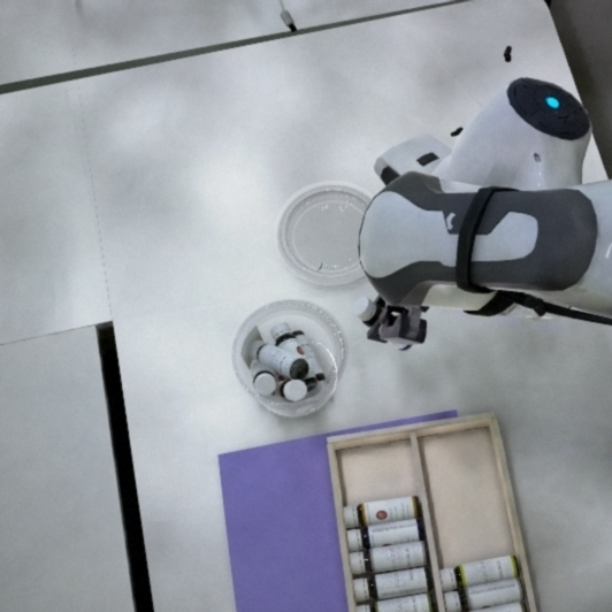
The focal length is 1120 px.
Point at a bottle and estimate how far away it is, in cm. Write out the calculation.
Position in the image: (405, 507)
Endpoints: (357, 515), (419, 506)
Apparent size = sqrt((419 - 357)^2 + (515 - 506)^2) = 63 px
Actual size: about 6.4 cm
Depth = focal length * actual size / apparent size = 1120 * 6.4 / 63 = 113.8 cm
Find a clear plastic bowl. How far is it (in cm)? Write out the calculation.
Position in the image: (323, 347)
Endpoints: (232, 336), (342, 375)
Apparent size = sqrt((342 - 232)^2 + (375 - 336)^2) = 117 px
Actual size: about 12.4 cm
Depth = focal length * actual size / apparent size = 1120 * 12.4 / 117 = 118.7 cm
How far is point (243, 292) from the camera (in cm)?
126.6
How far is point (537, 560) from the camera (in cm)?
114.4
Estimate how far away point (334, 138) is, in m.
1.341
